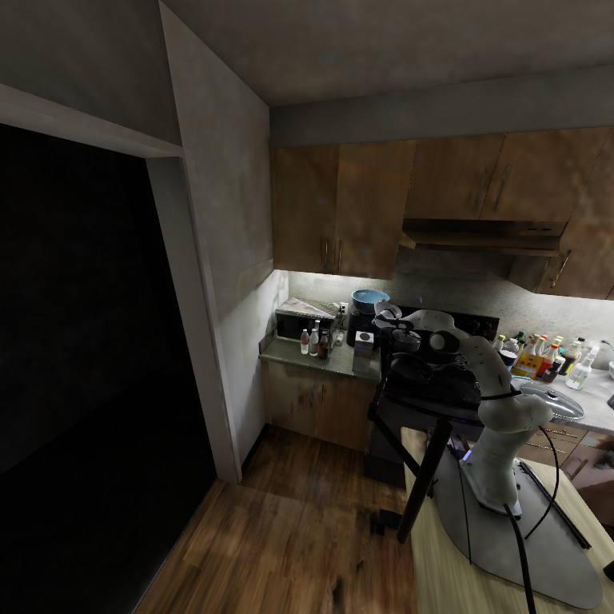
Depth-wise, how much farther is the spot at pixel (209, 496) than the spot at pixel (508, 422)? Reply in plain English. 0.79 m farther.
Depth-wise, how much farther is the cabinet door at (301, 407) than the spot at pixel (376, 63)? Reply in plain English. 0.83 m farther.
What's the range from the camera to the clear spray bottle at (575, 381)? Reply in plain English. About 1.33 m.
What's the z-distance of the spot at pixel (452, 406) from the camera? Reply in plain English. 1.22 m or so.
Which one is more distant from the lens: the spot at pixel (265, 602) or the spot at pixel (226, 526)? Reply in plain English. The spot at pixel (226, 526) sits farther back.
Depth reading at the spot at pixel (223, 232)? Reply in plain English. About 1.05 m from the camera.
